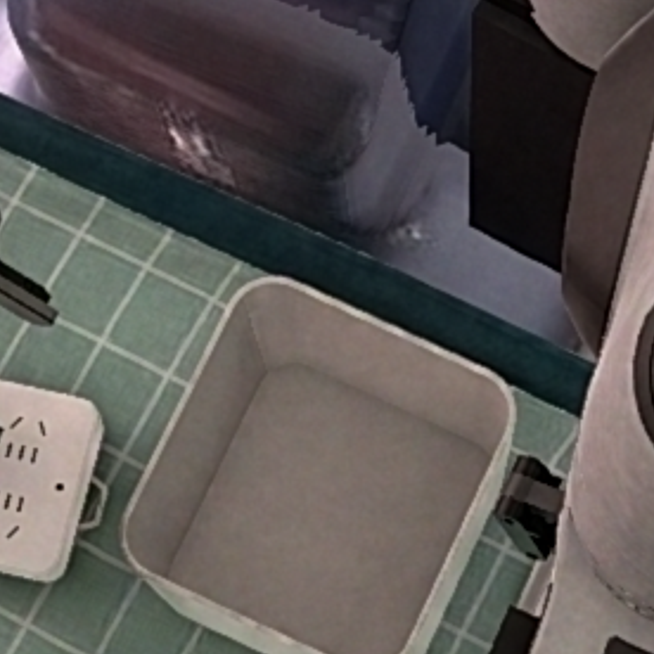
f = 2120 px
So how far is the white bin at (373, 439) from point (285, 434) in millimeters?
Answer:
~44mm
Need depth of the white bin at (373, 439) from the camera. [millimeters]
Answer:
~1067mm
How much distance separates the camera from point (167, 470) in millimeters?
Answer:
~961mm
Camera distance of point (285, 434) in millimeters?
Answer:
~1070mm
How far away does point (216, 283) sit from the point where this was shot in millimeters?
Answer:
~1098mm
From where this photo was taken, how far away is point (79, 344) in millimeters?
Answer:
~1093mm
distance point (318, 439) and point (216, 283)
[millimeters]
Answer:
~99mm
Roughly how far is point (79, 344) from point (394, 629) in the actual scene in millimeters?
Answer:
~218mm
